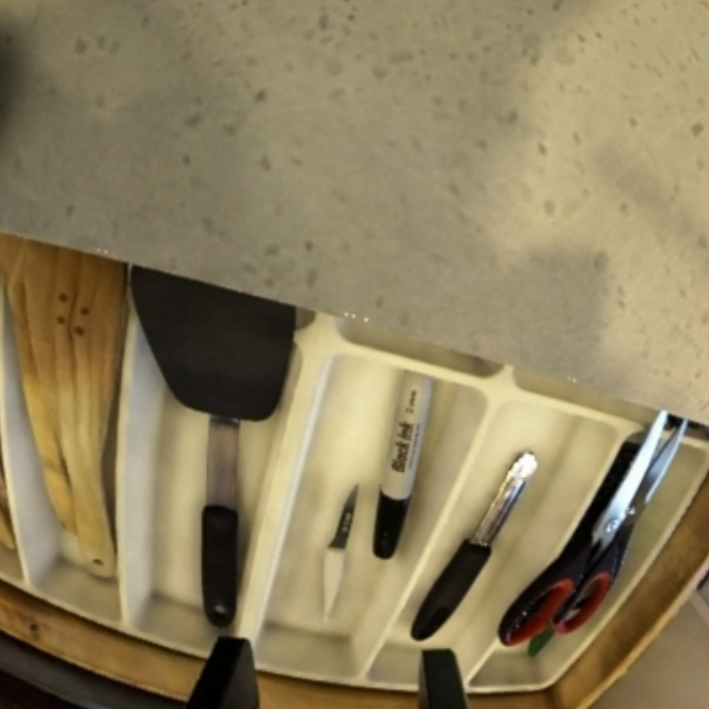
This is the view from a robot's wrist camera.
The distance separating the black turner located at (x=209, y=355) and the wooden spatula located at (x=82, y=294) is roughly 2.9 in.
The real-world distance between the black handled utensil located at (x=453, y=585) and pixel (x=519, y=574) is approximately 1.9 in.
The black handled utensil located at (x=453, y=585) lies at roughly 11.8 in from the camera.
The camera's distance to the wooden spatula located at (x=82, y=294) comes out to 7.8 in.
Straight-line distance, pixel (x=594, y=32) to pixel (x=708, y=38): 1.6 in.
